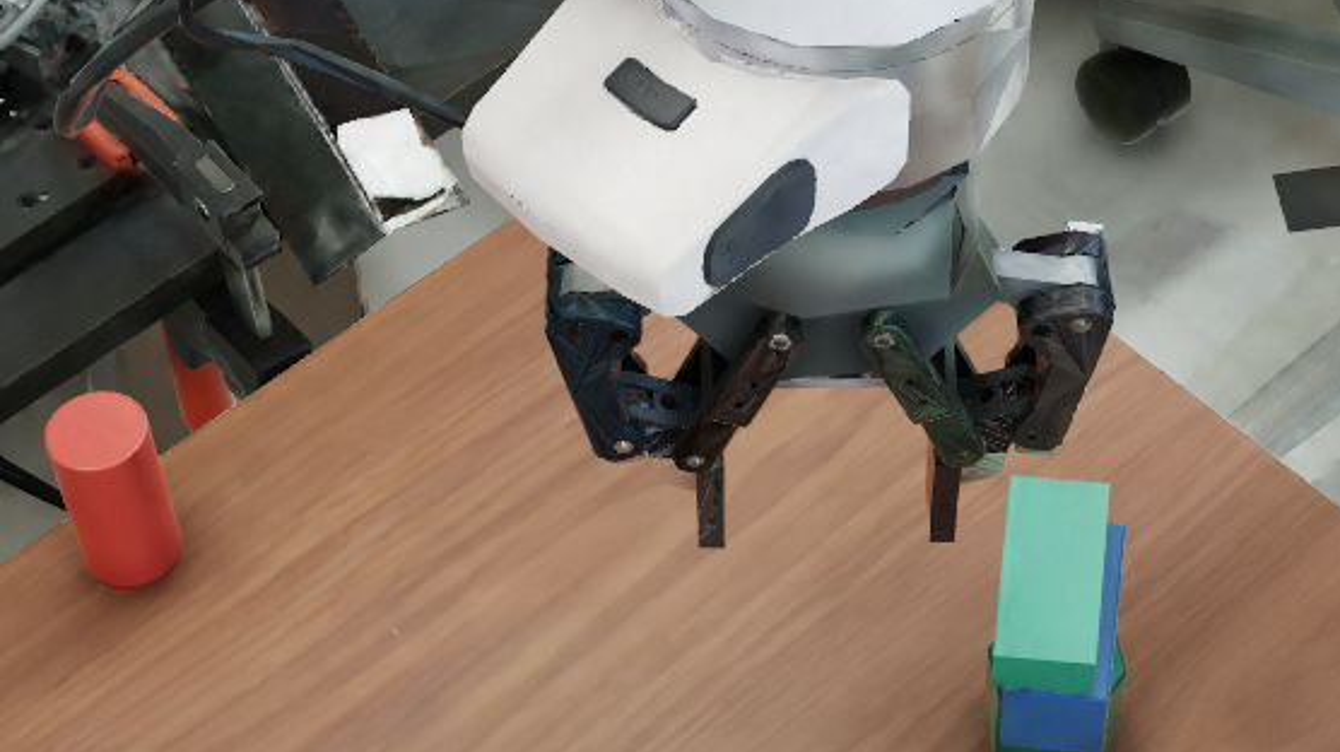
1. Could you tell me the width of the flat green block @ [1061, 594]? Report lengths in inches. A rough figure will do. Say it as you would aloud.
One inch.
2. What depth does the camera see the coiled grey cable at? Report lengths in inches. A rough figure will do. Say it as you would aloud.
Forty-two inches.
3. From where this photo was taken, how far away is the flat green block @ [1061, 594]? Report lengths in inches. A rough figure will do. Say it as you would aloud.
Thirty-three inches.
